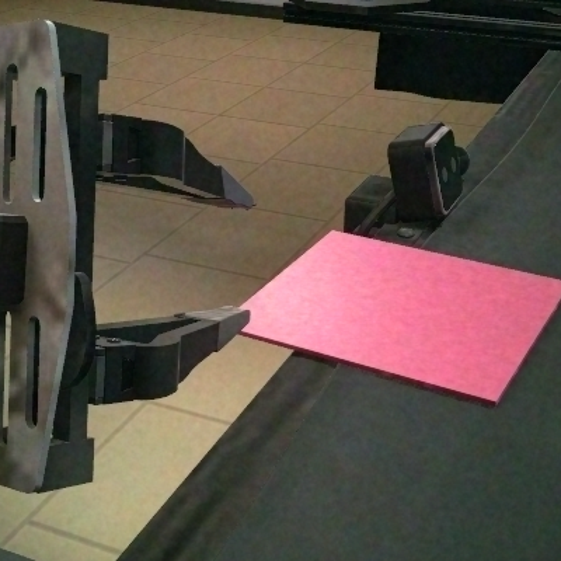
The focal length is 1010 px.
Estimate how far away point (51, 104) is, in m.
0.313
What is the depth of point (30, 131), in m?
0.320
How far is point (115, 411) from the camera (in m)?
1.742
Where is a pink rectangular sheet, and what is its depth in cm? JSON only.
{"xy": [352, 293], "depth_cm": 48.8}
